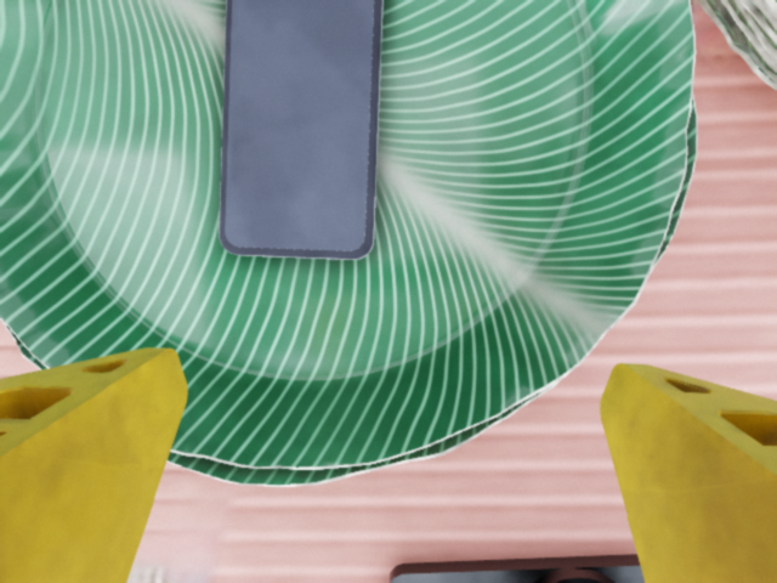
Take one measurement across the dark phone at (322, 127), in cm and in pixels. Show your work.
Actual size ≈ 7.0 cm
Opposite edges: (222, 124), (378, 130)
Apparent size = sqrt((378 - 222)^2 + (130 - 124)^2) = 156 px
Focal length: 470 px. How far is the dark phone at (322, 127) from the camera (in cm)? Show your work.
Depth = focal length * actual size / apparent size = 470 * 7.0 / 156 = 21.1 cm
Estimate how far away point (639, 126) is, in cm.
19.5
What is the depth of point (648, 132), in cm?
19.3
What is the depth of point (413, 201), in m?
0.214
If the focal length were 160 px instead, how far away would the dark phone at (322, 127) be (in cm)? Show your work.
Depth = focal length * actual size / apparent size = 160 * 7.0 / 156 = 7.2 cm
